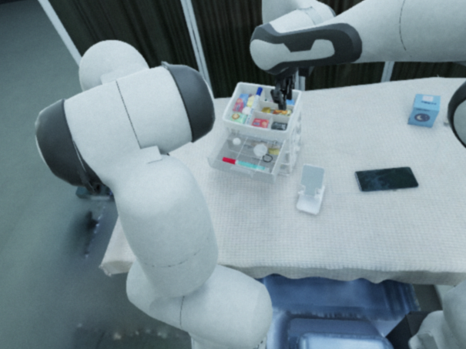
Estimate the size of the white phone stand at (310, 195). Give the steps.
True span ≈ 14.6 cm
Endpoints: (308, 212), (315, 165)
Span in pixels = √((315 − 308)² + (212 − 165)²) = 48 px
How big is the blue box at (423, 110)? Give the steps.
True span ≈ 10.6 cm
Endpoints: (422, 126), (426, 94)
Span in pixels = √((426 − 422)² + (126 − 94)²) = 32 px
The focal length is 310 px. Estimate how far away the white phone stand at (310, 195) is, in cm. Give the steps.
Depth = focal length × true span / span in pixels = 310 × 14.6 / 48 = 94.3 cm
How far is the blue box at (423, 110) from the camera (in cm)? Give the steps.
Depth = focal length × true span / span in pixels = 310 × 10.6 / 32 = 102.7 cm
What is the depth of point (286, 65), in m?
0.571
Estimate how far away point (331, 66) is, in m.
1.750
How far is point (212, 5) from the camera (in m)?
1.404
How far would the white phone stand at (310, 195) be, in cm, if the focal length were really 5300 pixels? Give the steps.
Depth = focal length × true span / span in pixels = 5300 × 14.6 / 48 = 1612.1 cm
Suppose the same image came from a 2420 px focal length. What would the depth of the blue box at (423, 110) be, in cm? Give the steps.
Depth = focal length × true span / span in pixels = 2420 × 10.6 / 32 = 801.6 cm
